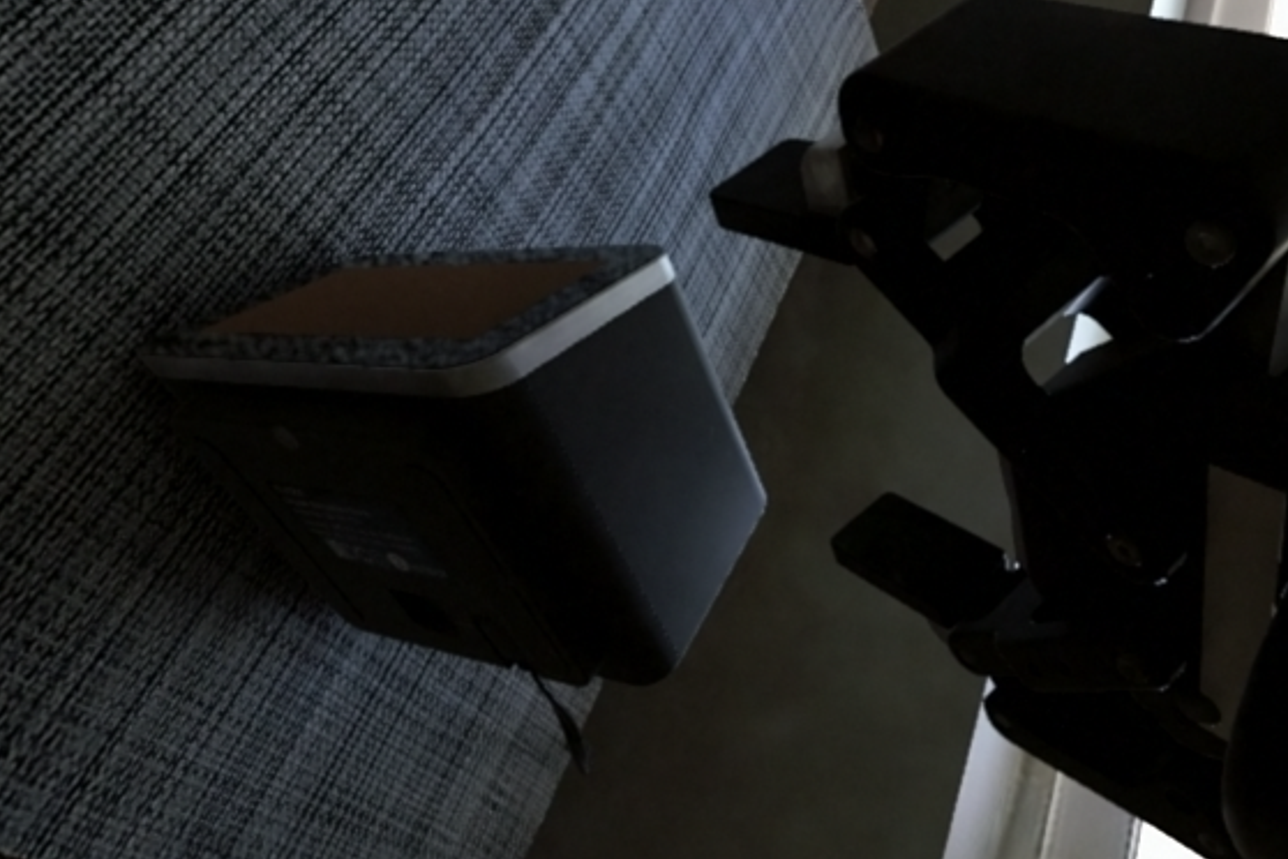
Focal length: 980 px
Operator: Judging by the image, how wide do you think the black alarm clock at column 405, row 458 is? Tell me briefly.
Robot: About 10.2 centimeters across.
